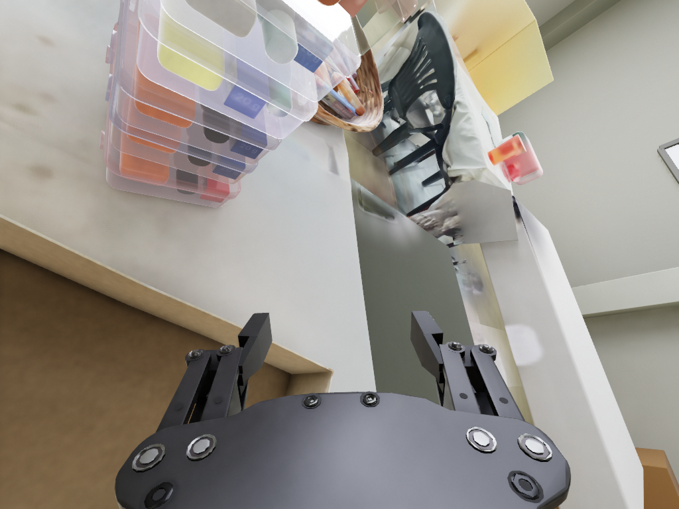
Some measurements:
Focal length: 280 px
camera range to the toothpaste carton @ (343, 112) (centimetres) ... 50.2
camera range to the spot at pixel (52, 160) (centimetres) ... 21.8
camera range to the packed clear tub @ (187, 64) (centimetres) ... 15.3
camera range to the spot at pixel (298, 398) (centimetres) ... 7.3
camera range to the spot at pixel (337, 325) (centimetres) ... 36.7
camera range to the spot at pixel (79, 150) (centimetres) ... 23.3
